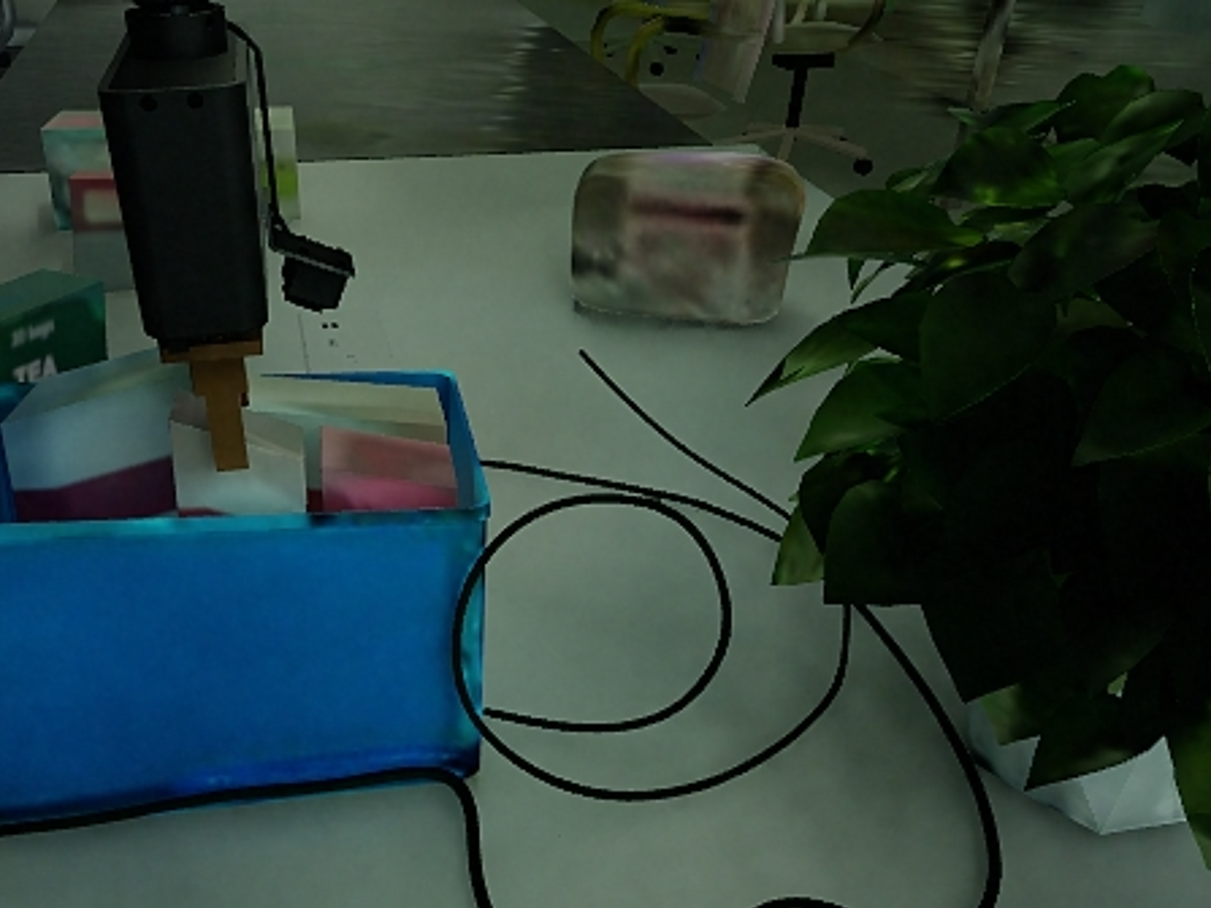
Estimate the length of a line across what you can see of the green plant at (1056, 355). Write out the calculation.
Physical size ≈ 35.4 cm
Edges: (1056, 100), (1056, 810)
Size in the image = 810 − 100 = 710 px
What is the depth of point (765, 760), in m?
0.638
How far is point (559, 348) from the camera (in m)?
1.118
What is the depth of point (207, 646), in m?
0.565
